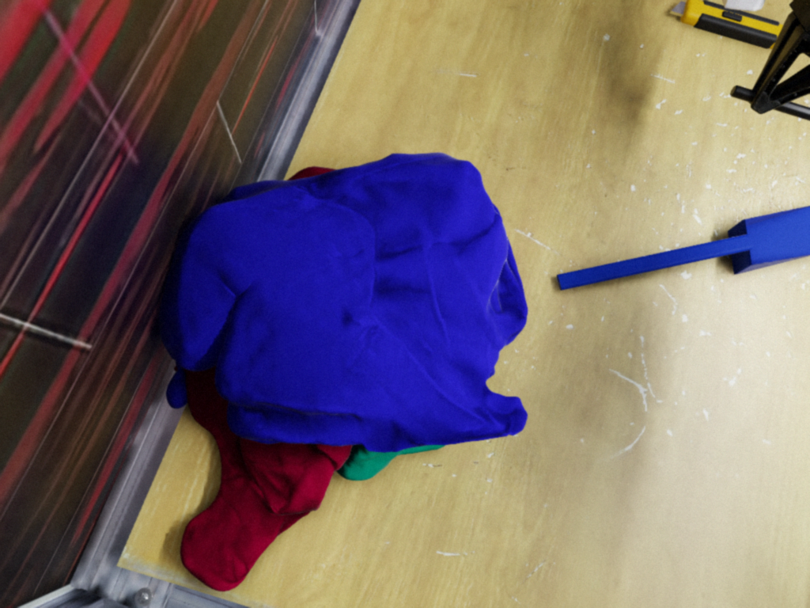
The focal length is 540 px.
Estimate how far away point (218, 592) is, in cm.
50.6
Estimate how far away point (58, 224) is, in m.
0.327
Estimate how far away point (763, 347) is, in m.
0.596
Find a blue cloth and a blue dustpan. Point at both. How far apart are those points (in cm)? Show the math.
Blue cloth: pixel (269, 297), depth ~ 45.2 cm
Blue dustpan: pixel (758, 248), depth ~ 62.1 cm
Gap in the image plane ~ 52.0 cm
Depth gap = 62.1 - 45.2 = 16.9 cm
Straight-line distance = sqrt(gap in the image plane**2 + depth gap**2) = sqrt(52.0**2 + 16.9**2) = 54.7 cm
